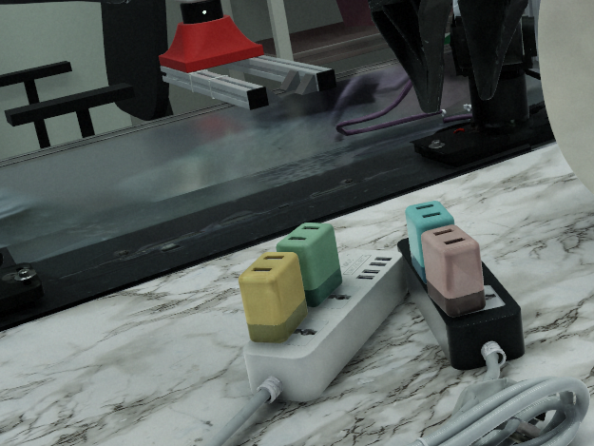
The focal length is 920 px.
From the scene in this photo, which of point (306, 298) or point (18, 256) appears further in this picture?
point (18, 256)

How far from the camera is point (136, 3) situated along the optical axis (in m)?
2.215

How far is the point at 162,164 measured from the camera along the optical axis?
114.8cm

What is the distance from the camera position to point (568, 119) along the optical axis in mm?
721

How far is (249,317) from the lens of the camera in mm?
581

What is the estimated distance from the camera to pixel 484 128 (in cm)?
97.7

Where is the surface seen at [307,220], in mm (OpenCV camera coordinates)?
(10, -3, 869)

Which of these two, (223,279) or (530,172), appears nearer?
(223,279)

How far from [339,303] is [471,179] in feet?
1.094

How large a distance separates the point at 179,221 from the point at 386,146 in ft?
0.874

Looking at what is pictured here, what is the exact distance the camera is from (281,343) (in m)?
0.582

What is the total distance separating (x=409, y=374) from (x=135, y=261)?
0.348m

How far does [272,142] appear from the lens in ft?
3.806

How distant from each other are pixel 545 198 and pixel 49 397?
45.1cm

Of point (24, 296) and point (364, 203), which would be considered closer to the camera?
point (24, 296)

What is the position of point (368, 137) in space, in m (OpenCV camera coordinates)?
(0.087, -0.104, 1.106)

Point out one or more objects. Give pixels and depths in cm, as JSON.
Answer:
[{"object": "pink plug", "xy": [441, 258], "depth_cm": 55.6}, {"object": "white power strip", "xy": [335, 330], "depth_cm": 59.1}, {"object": "yellow plug", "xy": [265, 319], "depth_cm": 57.6}]

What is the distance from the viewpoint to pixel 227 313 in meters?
0.714
